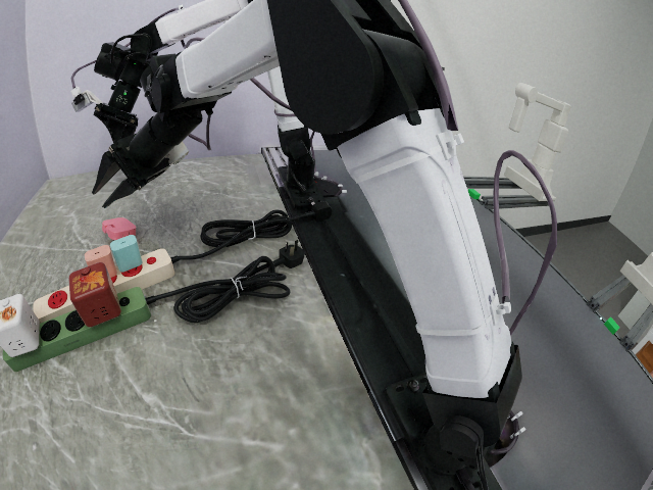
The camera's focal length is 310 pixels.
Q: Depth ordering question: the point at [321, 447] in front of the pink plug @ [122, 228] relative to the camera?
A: yep
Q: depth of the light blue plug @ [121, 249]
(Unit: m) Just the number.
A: 0.389
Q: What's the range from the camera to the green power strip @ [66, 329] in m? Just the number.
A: 0.311
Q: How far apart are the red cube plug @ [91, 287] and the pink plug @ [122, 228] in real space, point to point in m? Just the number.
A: 0.237
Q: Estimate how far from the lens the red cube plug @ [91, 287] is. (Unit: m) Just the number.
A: 0.304
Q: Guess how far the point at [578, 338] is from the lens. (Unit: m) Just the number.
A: 0.430
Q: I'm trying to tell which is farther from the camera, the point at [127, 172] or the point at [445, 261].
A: point at [127, 172]
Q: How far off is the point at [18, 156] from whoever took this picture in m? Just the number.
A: 0.535
